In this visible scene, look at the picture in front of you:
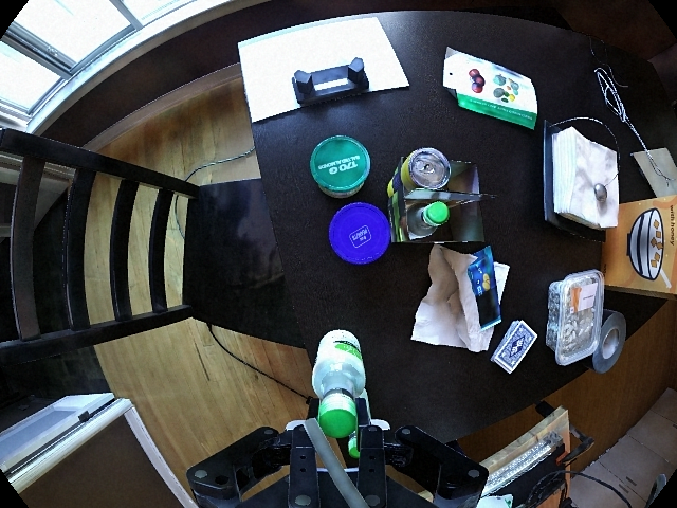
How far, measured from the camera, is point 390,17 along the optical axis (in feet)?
1.451

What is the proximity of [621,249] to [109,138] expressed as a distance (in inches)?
90.93

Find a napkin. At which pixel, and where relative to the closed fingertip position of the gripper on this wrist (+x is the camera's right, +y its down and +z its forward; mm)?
(456, 310), offset (207, -12, 273)

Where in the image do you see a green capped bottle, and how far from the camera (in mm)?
(348,368), 216 mm

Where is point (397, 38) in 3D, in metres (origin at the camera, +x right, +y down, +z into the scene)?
(0.122, -0.448, 0.444)

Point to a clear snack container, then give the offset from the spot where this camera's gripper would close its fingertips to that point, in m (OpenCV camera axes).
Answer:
[566,328], offset (0.436, 0.032, 0.213)

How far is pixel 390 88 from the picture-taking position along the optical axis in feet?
1.452

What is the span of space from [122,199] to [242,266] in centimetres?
37.6

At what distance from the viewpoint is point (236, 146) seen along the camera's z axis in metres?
1.196

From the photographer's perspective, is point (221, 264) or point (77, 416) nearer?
point (221, 264)

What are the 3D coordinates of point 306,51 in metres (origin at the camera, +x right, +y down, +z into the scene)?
(-0.064, -0.400, 0.441)

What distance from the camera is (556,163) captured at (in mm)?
404

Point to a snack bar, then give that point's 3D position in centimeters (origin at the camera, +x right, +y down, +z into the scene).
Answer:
(485, 268), at (25.5, 2.5, 43.4)

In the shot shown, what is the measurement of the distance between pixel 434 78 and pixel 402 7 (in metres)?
0.953

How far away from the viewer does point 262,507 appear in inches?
2.81

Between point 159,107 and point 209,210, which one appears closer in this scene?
point 209,210

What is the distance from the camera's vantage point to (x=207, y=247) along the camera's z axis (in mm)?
747

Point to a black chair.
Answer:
(224, 248)

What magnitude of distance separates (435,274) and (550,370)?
1.275 feet

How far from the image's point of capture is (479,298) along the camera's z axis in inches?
17.14

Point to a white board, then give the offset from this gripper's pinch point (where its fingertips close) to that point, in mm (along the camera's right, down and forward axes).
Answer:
(367,43), offset (59, -531, 265)

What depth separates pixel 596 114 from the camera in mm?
440
